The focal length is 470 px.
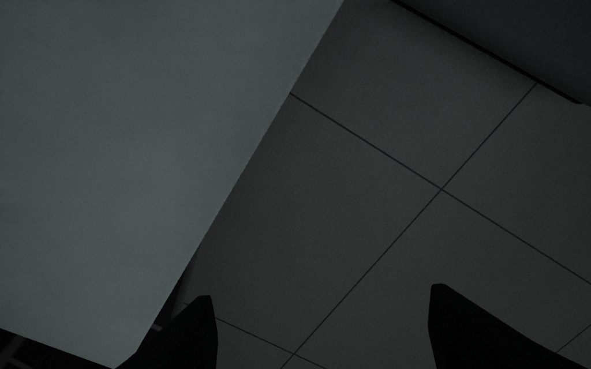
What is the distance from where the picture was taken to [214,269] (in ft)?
3.738

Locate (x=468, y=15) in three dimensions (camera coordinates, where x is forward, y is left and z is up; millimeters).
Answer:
(696, -256, 249)

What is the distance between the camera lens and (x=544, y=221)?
3.568 feet

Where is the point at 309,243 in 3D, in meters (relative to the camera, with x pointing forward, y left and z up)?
(1.107, -0.032, -0.138)

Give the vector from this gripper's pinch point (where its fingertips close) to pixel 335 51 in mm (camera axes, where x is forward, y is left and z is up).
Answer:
(791, -71, 287)

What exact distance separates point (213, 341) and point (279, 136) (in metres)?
0.884

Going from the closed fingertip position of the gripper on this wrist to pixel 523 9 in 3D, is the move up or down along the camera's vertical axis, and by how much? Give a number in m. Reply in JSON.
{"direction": "up", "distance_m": 0.287}

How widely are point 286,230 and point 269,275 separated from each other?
0.455ft

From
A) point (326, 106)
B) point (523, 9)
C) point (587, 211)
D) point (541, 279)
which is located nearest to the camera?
point (523, 9)

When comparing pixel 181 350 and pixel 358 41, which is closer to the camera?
pixel 181 350

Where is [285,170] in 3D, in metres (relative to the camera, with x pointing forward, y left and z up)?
(1.020, 0.021, 0.031)

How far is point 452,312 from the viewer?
3.69 inches

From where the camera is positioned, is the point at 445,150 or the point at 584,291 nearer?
the point at 445,150

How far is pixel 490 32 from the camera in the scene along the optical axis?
0.709 meters

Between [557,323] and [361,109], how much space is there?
80.5 centimetres

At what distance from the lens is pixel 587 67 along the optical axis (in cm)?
73.0

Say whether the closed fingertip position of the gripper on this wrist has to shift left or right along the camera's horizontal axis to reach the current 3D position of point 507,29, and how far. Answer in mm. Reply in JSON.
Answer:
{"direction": "right", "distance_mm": 310}

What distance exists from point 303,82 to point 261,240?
38.6cm

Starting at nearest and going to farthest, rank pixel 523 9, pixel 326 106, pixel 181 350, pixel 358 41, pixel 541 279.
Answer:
pixel 181 350, pixel 523 9, pixel 358 41, pixel 326 106, pixel 541 279

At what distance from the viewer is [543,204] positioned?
3.500 feet

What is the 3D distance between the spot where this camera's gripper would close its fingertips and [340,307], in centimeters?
112.6

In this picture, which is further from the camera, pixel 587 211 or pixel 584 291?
pixel 584 291

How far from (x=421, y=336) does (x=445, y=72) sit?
27.70 inches

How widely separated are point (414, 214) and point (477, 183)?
5.98 inches

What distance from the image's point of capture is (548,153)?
100.9 cm

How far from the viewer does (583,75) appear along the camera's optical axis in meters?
0.737

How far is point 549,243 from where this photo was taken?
43.96 inches
